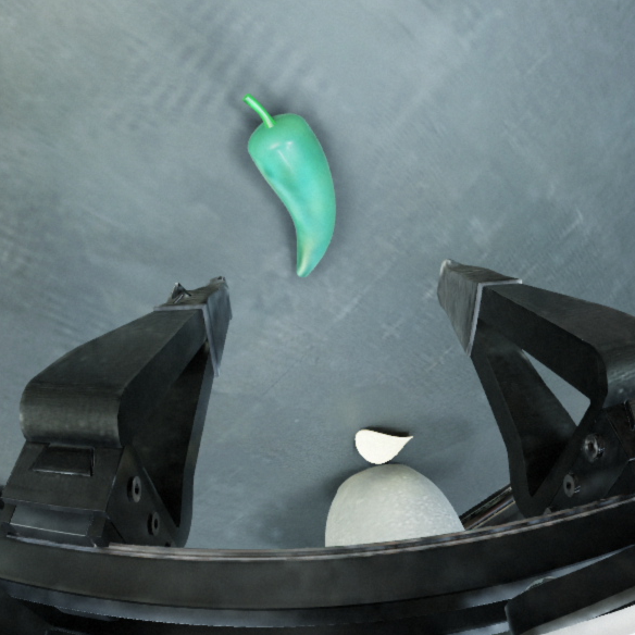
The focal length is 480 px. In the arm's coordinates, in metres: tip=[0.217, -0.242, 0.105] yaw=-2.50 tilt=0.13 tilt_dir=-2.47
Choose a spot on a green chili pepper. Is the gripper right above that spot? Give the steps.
Green chili pepper: at (306, 193)
Spot straight below the gripper: (296, 184)
Offset right in the image: about 0.004 m
Offset up in the image: about -0.006 m
Image right, in the arm's axes = (cos(yaw), sin(yaw)) = (cos(-2.50), sin(-2.50)) = (-0.801, -0.598)
Image up, in the arm's axes = (-sin(yaw), cos(yaw)) = (0.598, -0.801)
Move = offset right * image right + offset up * image up = 0.004 * (-0.801, -0.598) + (-0.006) * (0.598, -0.801) = (-0.007, 0.002) m
Target = tip + move = (0.217, -0.242) + (-0.007, 0.002) = (0.210, -0.240) m
Length of the move = sqrt((-0.007)^2 + 0.002^2) = 0.007 m
Lined up (within 0.02 m)? 0.007 < 0.02, so yes
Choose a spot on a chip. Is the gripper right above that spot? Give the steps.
Chip: at (377, 453)
Spot straight below the gripper: (296, 184)
Offset right in the image: about 0.055 m
Offset up in the image: about -0.242 m
Image right, in the arm's axes = (cos(yaw), sin(yaw)) = (cos(-2.50), sin(-2.50)) = (-0.801, -0.598)
Image up, in the arm's axes = (-sin(yaw), cos(yaw)) = (0.598, -0.801)
Move = offset right * image right + offset up * image up = 0.055 * (-0.801, -0.598) + (-0.242) * (0.598, -0.801) = (-0.189, 0.161) m
Target = tip + move = (0.217, -0.242) + (-0.189, 0.161) = (0.028, -0.081) m
Length of the move = sqrt((-0.189)^2 + 0.161^2) = 0.248 m
Lined up (within 0.02 m)? 0.248 >= 0.02, so no
